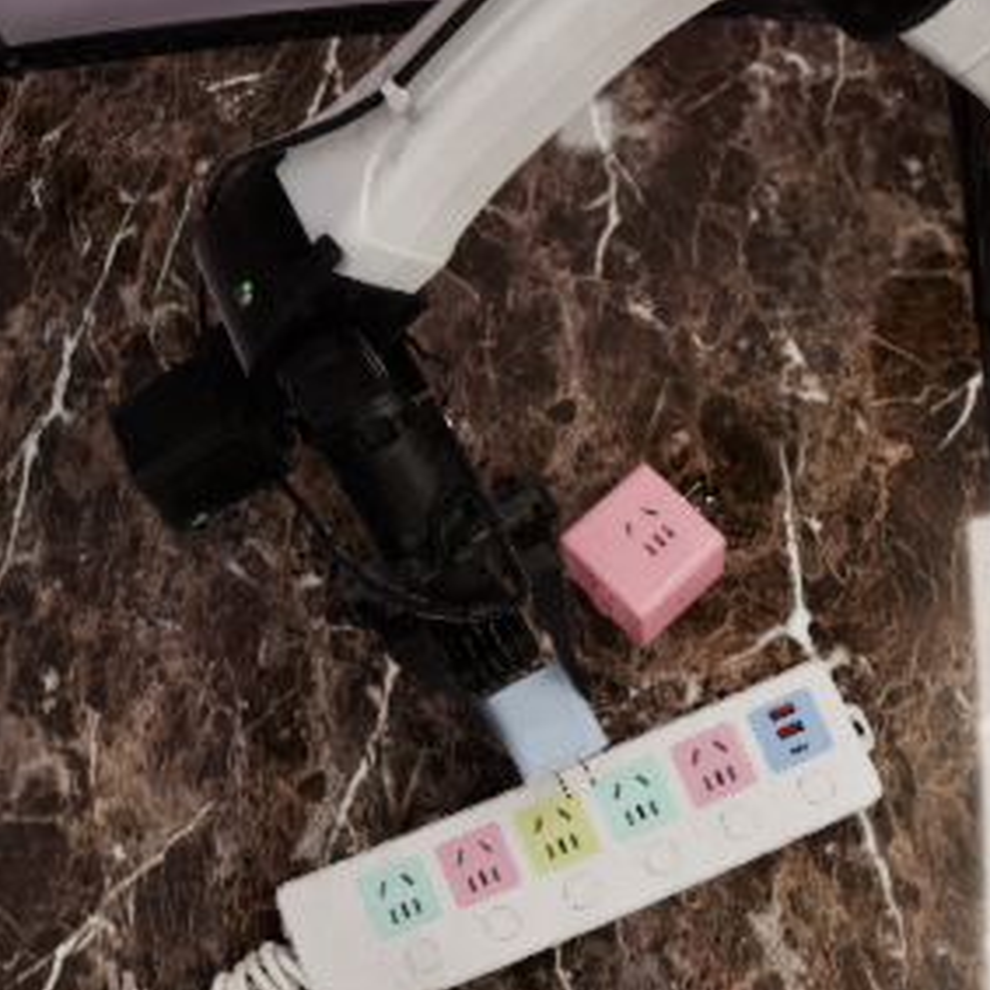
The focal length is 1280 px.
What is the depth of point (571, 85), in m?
0.410
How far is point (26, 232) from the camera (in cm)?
77.6
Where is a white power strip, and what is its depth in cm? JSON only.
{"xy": [495, 862], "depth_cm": 61.1}
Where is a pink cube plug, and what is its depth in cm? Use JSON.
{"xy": [645, 557], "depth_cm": 62.4}
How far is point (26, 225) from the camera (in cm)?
77.8
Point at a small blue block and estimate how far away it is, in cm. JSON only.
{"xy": [533, 708], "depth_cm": 57.8}
